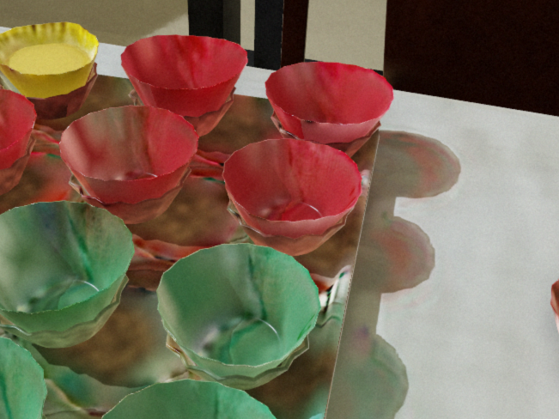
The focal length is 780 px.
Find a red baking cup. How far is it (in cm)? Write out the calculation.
Pixel: (214, 63)
Edges: (125, 72), (238, 78)
Span in pixels = sqrt((238 - 125)^2 + (78 - 72)^2) = 113 px
Physical span: about 4.2 cm
Distance from the camera = focal length * physical span / span in pixels = 780 * 4.2 / 113 = 29.0 cm
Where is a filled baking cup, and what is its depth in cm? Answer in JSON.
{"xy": [71, 52], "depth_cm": 29.7}
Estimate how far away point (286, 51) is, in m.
0.746
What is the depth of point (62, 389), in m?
0.199
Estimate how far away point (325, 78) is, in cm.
28.5
